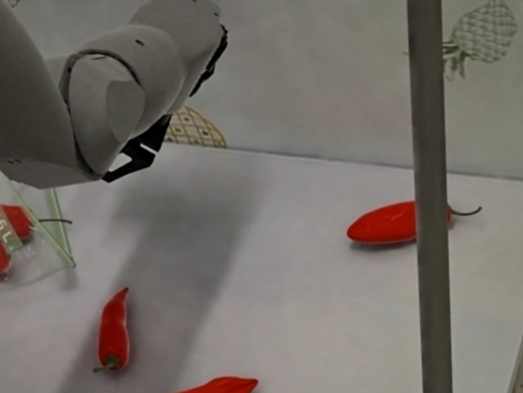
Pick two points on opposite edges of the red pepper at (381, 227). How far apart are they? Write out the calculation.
Physical span ≈ 4.1 cm
Opposite edges: (379, 208), (384, 243)
Span in pixels = sqrt((384 - 379)^2 + (243 - 208)^2) = 35 px
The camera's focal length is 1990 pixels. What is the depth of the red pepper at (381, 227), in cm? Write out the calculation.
Depth = focal length * physical span / span in pixels = 1990 * 4.1 / 35 = 233.1 cm
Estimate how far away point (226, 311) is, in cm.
227.4
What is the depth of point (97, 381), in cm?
219.5
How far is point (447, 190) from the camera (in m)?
2.42
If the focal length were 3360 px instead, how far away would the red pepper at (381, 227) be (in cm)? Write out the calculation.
Depth = focal length * physical span / span in pixels = 3360 * 4.1 / 35 = 393.6 cm
